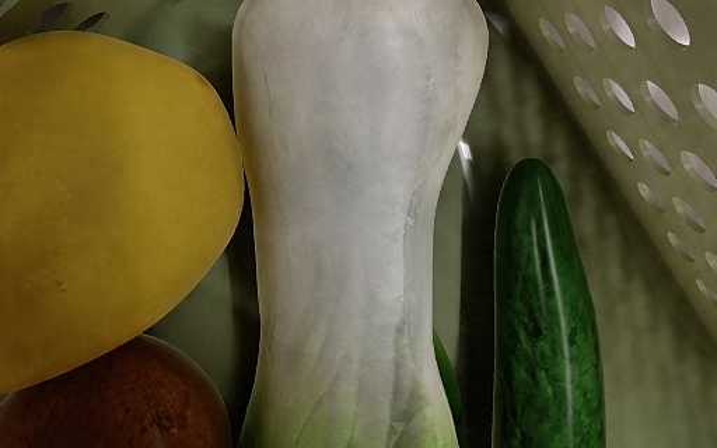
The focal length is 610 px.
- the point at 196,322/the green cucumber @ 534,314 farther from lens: The point at 196,322
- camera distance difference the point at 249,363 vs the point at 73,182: 3.0in
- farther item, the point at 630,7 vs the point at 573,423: The point at 573,423
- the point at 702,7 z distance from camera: 3.0in
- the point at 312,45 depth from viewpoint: 4.1in
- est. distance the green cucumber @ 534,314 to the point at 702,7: 3.1in
